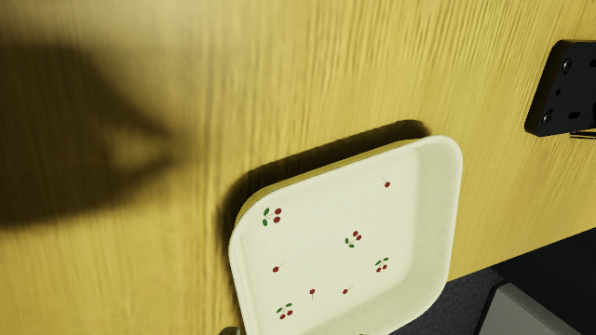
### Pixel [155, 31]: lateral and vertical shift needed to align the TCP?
6cm to the left, 7cm up

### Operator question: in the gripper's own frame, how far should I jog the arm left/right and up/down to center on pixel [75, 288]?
10cm to the left, 5cm down

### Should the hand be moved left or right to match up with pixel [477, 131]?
right

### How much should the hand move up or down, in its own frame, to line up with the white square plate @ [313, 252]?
7cm down

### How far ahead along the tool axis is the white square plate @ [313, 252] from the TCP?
14cm

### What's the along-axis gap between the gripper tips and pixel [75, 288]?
8cm

